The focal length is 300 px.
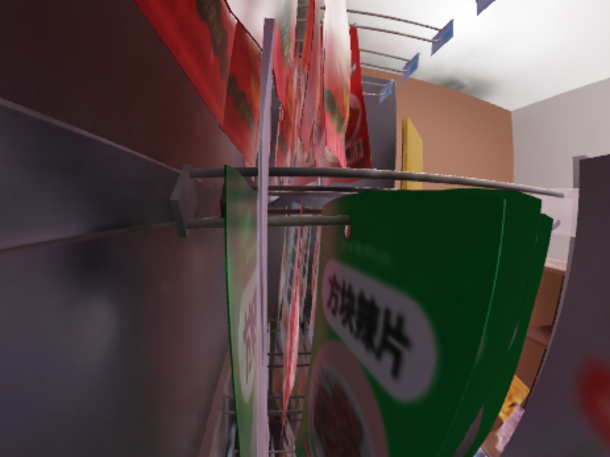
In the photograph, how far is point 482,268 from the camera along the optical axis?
0.08 metres

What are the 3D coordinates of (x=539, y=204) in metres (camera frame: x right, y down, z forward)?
(0.085, -0.010, 0.084)

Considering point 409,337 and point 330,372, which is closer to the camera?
point 409,337

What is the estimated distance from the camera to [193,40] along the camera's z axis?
84mm

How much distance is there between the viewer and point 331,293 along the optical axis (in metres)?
0.20

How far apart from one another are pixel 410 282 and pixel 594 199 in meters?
0.08

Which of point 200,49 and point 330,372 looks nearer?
point 200,49

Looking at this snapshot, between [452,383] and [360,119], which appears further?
[360,119]

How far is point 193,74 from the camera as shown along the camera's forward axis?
0.10 metres

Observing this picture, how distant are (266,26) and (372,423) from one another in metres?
0.16

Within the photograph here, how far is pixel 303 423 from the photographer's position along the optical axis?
0.23m

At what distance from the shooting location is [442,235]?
96 mm

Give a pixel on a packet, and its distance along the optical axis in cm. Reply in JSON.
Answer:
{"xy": [420, 300], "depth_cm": 10.4}

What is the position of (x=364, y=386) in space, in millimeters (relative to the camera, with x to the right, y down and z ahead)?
(33, 82, 139)

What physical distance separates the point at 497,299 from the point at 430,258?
0.124 ft

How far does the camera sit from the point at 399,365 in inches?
4.38

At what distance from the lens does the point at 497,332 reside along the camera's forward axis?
0.321ft

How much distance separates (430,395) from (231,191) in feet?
0.32
